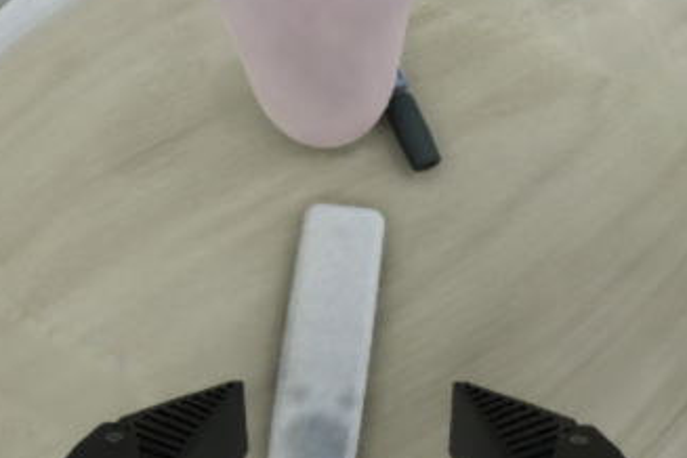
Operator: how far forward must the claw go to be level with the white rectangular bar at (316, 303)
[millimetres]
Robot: about 49 mm
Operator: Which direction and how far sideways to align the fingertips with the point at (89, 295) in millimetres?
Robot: 144 mm to the left
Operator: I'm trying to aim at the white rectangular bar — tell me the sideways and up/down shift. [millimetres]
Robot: 15 mm to the left / 31 mm up
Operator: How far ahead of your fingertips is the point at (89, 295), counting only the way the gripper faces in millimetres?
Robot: about 62 mm
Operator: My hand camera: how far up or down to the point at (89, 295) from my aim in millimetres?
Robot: 25 mm up
